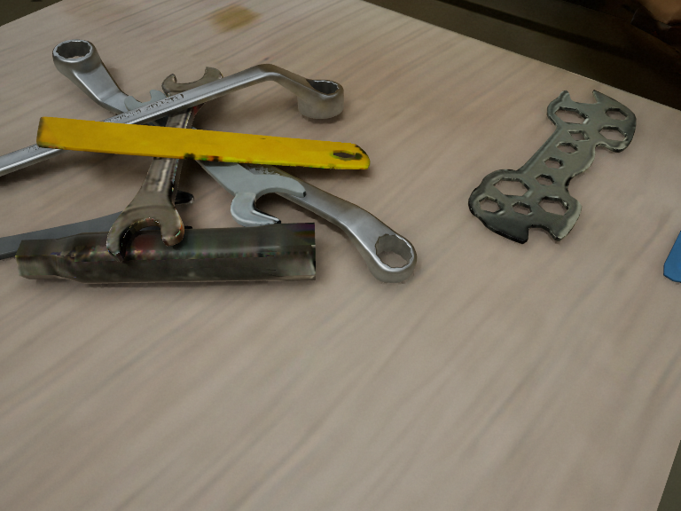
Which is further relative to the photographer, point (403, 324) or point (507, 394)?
point (403, 324)

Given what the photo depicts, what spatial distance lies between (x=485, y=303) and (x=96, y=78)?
0.25 m

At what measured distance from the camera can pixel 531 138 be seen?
33.1 cm

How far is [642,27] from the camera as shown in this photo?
1.18 m

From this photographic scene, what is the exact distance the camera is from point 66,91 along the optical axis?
0.35 meters

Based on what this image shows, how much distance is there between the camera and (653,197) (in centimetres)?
30.1

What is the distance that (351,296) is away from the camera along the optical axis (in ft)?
0.82

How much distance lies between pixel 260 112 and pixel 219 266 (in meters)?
0.13

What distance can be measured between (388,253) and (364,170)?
5.8cm

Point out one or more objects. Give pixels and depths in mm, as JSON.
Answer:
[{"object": "rusty open end wrench", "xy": [158, 177], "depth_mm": 260}, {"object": "multi hole flat spanner", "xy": [521, 223], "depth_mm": 279}, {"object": "silver ring wrench", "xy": [330, 95], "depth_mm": 321}]

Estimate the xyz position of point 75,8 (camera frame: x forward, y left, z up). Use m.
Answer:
(0.415, 0.185, 0.172)

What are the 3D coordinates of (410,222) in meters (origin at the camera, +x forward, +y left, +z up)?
(0.283, -0.033, 0.016)

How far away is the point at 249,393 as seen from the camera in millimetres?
219

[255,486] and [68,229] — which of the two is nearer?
[255,486]

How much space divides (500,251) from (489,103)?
0.12 meters

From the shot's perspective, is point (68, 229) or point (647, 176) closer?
point (68, 229)

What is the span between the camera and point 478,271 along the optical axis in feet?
0.86

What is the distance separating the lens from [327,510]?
19.2 cm
